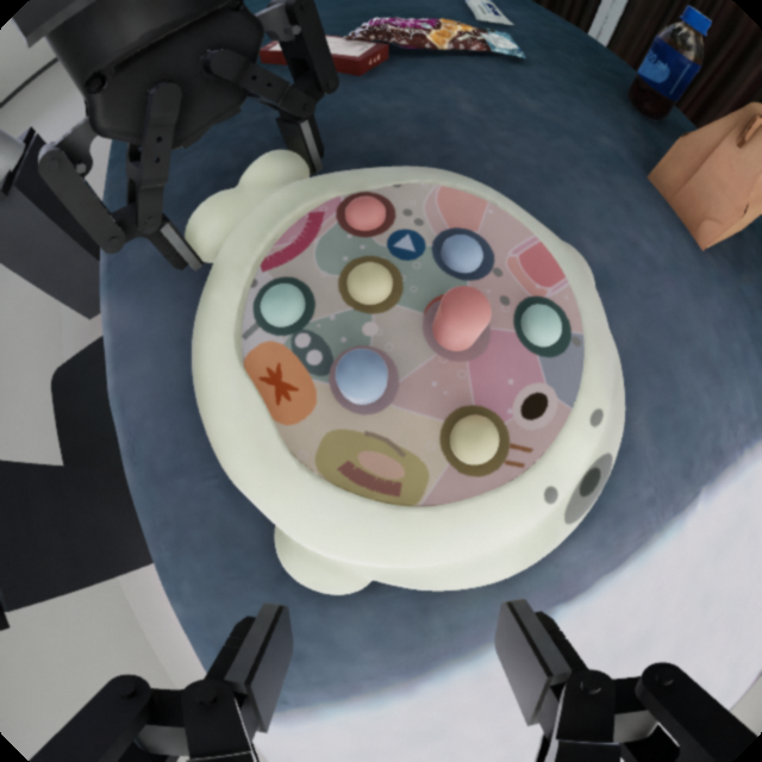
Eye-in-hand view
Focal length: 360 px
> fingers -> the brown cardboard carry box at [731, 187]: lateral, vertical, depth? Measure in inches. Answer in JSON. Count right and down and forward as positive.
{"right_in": 10.5, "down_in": -8.9, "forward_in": 2.5}
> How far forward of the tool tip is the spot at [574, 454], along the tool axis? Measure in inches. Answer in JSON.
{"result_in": 1.4}
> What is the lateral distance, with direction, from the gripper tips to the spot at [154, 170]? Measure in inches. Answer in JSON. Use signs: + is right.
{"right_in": -3.8}
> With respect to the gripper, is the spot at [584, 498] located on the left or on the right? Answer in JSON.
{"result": "right"}
